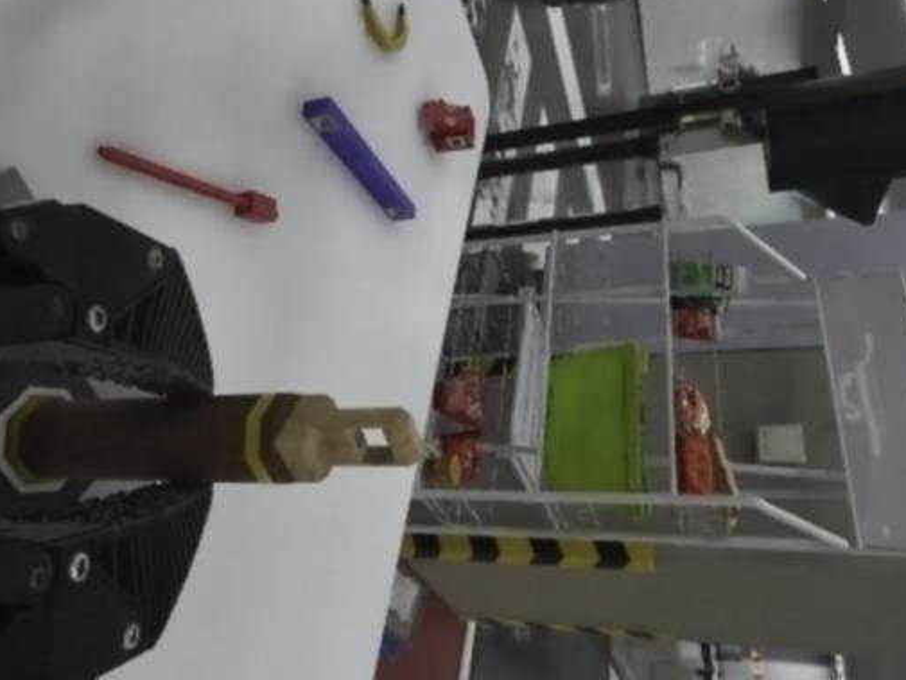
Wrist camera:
The rod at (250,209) relative to the end effector axis, up/down, as seen from the wrist camera? [meters] Digits only. Positive means down.
Answer: -0.113
I'd like the distance from the camera to the rod. [meters] Digits only.
Answer: 0.361
